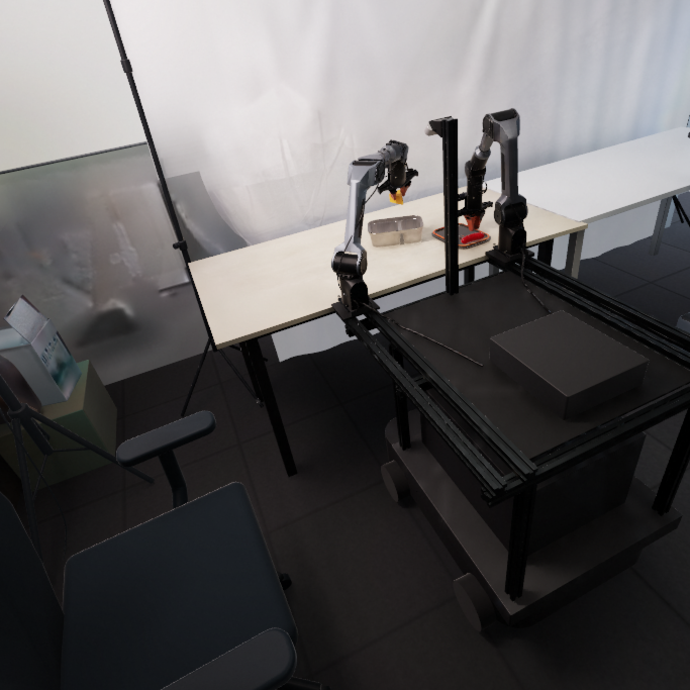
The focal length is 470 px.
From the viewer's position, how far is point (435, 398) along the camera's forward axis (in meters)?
1.404

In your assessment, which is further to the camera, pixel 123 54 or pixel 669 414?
pixel 123 54

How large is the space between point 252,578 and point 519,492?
61.8cm

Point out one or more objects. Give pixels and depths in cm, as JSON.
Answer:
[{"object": "lunch box", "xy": [413, 225], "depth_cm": 190.6}]

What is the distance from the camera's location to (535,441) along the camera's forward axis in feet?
3.154

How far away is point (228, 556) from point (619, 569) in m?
1.116

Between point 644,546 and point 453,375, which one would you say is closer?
point 453,375

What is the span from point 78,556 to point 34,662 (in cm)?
29.2

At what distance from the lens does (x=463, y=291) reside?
149.9 cm

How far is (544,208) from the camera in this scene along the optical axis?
1911mm

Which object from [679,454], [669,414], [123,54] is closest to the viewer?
[669,414]

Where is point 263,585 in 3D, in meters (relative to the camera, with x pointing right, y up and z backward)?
(-0.181, -0.532, -1.044)

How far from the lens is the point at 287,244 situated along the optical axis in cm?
198.7

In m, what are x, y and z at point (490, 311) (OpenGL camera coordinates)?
(0.434, 0.101, -1.381)

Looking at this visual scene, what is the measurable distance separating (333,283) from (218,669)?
3.781 ft

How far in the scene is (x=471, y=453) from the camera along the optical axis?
3.114ft

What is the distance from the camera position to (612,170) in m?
2.178

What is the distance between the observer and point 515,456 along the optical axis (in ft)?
3.040
